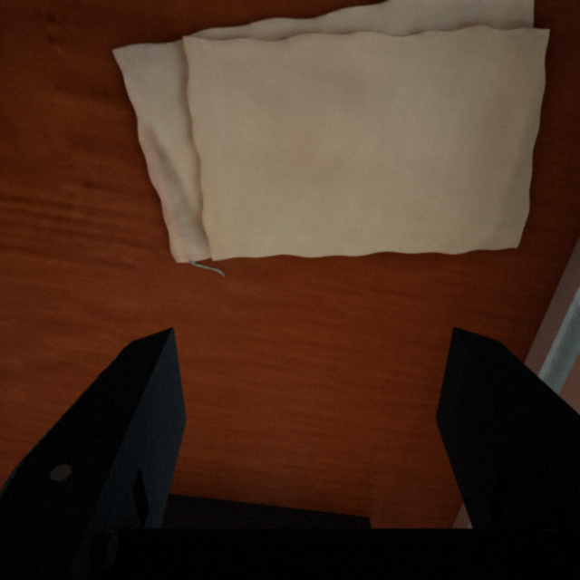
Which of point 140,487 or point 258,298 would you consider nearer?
point 140,487

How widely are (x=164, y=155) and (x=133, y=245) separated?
35mm

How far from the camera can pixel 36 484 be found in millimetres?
60

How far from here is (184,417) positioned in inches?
4.15

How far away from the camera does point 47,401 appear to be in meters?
0.202

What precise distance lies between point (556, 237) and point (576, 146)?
0.031 meters

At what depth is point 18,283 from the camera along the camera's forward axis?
175 mm

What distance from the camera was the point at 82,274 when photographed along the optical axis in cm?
17.3

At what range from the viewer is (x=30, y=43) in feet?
0.451

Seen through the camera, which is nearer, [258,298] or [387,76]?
[387,76]

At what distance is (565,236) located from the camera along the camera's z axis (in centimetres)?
16.5

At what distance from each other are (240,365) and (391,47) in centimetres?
12.5

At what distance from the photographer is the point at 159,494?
85mm

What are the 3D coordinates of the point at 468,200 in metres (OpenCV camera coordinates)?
(0.058, -0.029, 0.154)

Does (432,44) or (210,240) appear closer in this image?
(432,44)

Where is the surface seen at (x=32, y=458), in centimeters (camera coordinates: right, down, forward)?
(-3.4, 2.2, 6.4)
